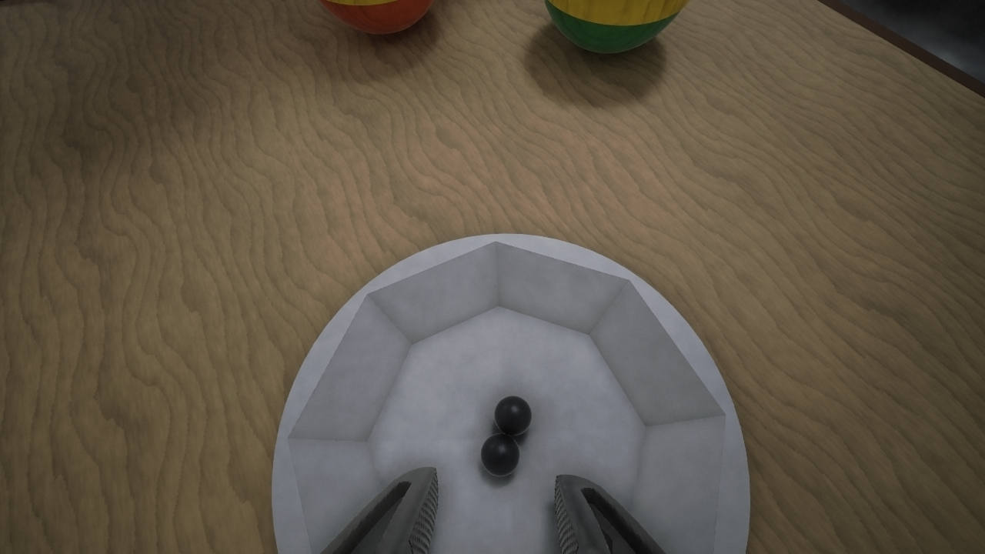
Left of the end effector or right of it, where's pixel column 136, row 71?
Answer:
left
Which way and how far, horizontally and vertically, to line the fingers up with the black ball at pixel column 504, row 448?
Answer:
right by 0.2 centimeters, up by 0.8 centimeters
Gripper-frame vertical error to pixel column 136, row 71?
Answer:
up by 14.4 centimeters
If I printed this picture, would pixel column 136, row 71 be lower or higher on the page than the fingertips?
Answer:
higher
